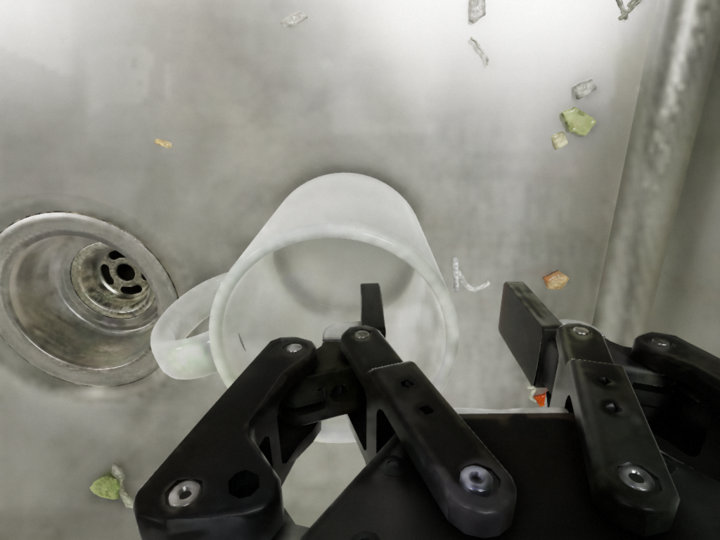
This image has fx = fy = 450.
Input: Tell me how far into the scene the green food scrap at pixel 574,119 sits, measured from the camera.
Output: 21.6cm
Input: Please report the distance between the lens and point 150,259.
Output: 24.9cm
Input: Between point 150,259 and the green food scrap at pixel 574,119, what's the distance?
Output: 23.3cm
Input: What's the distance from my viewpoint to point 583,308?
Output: 25.6cm
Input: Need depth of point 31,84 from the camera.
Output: 21.3cm
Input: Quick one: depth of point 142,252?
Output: 24.7cm
